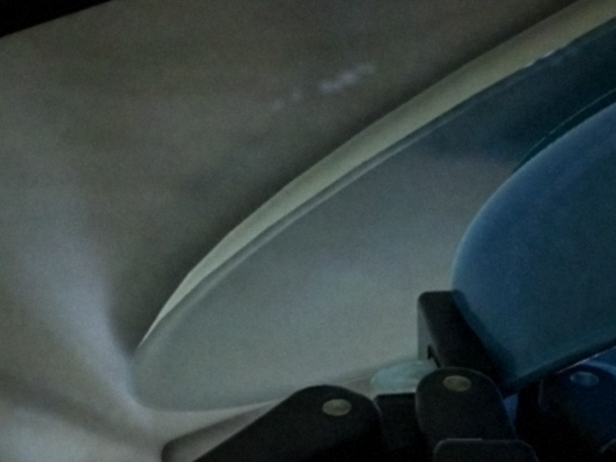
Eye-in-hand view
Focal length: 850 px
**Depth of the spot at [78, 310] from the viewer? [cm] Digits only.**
17.8

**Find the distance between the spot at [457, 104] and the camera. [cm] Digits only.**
12.6

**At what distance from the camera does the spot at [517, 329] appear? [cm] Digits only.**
13.3

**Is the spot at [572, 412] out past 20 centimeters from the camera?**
no

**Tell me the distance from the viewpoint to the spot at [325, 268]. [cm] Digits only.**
19.6

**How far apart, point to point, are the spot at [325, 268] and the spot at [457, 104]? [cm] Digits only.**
7.7

